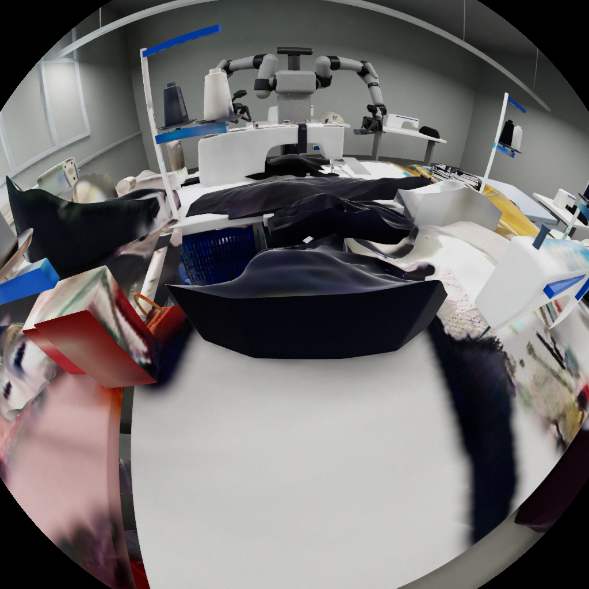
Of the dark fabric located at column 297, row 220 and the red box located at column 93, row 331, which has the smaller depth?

red box

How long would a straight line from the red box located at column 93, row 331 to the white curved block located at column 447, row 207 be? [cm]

83.9

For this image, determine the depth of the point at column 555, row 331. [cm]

34.2

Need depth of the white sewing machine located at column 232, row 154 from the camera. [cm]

73.2

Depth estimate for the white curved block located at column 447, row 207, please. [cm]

58.0

